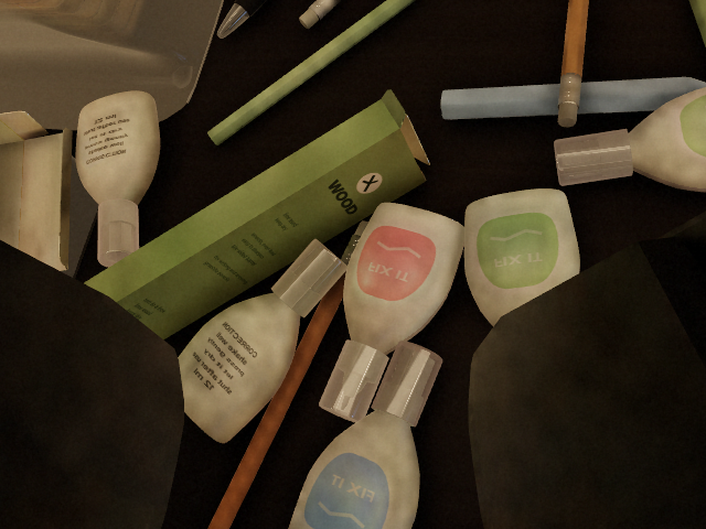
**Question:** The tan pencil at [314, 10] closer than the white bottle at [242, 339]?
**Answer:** nope

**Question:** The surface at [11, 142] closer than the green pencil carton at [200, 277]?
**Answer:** nope

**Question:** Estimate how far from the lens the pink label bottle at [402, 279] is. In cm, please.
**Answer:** around 28.6 centimeters

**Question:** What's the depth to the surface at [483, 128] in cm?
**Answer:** around 32.2 centimeters

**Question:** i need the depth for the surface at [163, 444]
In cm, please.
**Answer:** around 9.3 centimeters

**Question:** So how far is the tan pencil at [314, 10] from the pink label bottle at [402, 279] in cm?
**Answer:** around 14.2 centimeters

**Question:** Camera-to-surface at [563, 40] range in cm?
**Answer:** around 32.6 centimeters

